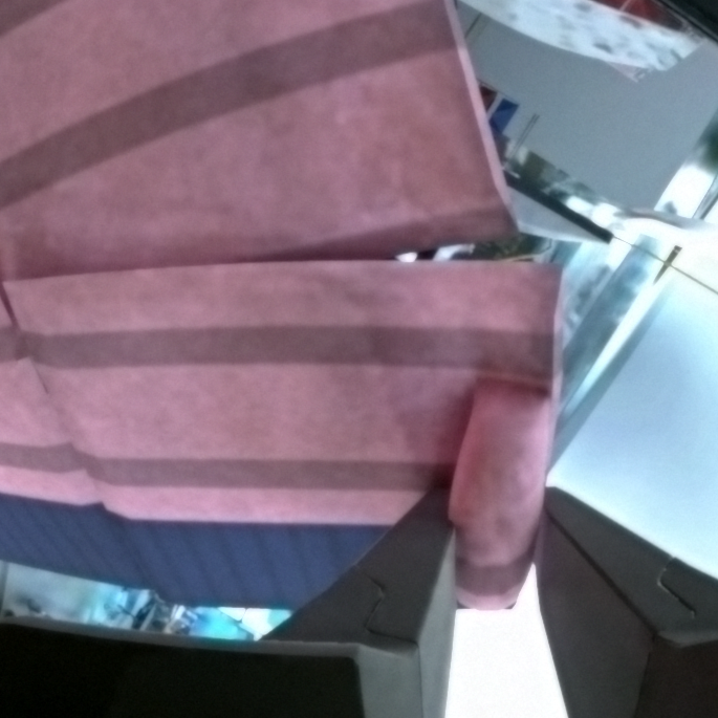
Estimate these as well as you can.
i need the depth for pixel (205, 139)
0.081 m or so.

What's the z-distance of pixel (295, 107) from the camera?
Its depth is about 0.078 m.

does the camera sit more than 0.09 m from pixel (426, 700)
nope

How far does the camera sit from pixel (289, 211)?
0.082 m from the camera.

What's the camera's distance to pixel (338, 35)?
The camera is 0.075 m from pixel (338, 35).

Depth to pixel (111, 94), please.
0.081 m, roughly.

